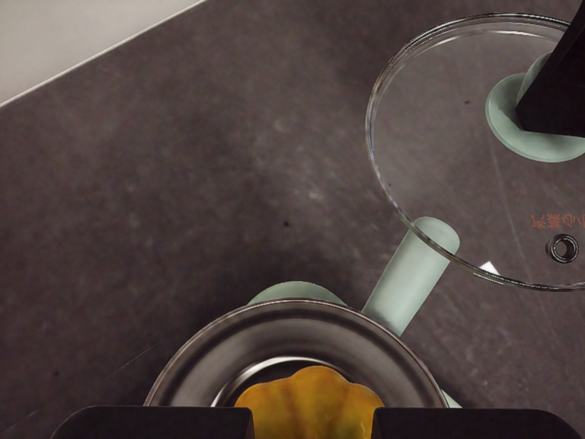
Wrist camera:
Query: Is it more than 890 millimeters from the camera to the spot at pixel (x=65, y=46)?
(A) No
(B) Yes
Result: A
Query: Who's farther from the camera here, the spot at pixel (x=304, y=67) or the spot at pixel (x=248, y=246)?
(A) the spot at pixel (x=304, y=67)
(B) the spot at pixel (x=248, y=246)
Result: A
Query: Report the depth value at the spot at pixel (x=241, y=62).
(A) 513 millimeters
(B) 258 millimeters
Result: A
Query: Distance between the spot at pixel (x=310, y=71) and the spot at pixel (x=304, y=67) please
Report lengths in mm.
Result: 8 millimeters
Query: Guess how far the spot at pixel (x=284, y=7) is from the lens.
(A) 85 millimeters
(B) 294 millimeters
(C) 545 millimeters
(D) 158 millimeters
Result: C
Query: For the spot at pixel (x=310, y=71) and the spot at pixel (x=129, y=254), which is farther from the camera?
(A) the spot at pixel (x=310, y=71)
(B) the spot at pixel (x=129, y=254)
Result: A
